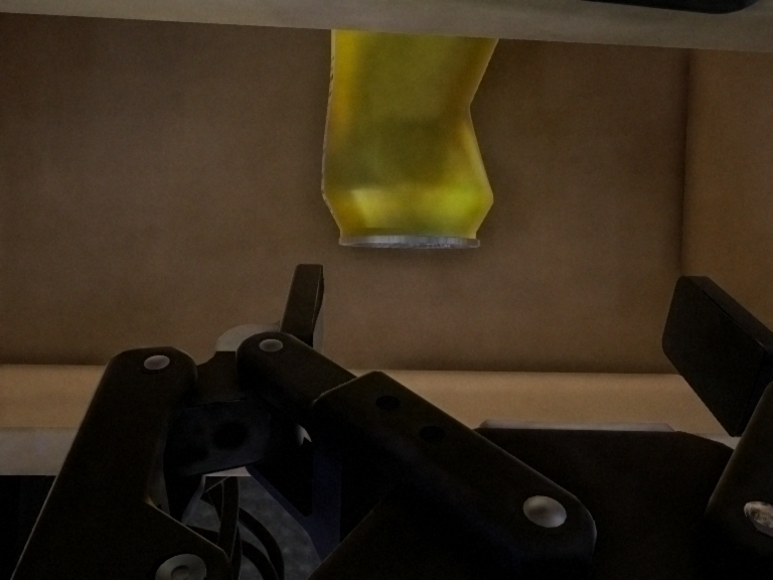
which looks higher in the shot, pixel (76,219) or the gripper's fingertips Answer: Pixel (76,219).
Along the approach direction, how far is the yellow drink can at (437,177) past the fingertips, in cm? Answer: 6.0 centimetres.
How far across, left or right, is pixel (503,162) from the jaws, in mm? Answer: Right 28 millimetres.
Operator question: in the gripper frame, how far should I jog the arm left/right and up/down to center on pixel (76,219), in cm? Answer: Left 15.6 centimetres; down 1.8 centimetres.
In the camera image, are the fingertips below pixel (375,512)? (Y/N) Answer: N.
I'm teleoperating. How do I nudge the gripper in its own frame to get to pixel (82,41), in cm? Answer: Left 15.2 centimetres; up 5.0 centimetres; forward 13.8 centimetres.
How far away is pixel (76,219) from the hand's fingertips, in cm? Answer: 19.1 centimetres.
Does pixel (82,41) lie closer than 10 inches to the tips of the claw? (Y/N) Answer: Y.
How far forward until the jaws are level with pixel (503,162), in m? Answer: 0.124 metres.
